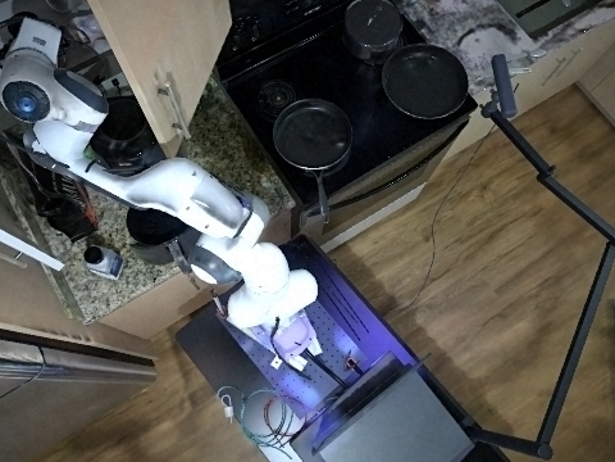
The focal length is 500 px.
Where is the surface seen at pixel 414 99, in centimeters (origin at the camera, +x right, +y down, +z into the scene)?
(39.0, -47.9, 182.7)

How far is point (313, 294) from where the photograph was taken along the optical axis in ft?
4.396

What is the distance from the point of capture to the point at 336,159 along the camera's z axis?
1.739 m

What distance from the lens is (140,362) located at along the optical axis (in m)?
2.185

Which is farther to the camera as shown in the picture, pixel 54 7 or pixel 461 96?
pixel 461 96

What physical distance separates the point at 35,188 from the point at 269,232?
87.3 centimetres

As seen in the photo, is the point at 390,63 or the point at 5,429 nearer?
the point at 5,429

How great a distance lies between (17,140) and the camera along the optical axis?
59.18 inches

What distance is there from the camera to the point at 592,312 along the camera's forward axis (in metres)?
1.280

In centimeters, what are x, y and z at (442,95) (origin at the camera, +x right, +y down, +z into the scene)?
(49.5, -49.6, 183.8)

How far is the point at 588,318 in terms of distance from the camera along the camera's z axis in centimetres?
127.5

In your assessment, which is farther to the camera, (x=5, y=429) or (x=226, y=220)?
(x=5, y=429)

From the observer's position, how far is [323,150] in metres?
1.750

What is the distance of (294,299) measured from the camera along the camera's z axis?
1.320 m

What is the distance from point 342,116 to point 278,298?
816 mm

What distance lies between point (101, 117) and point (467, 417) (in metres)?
1.442

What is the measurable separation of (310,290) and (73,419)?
51.15 inches
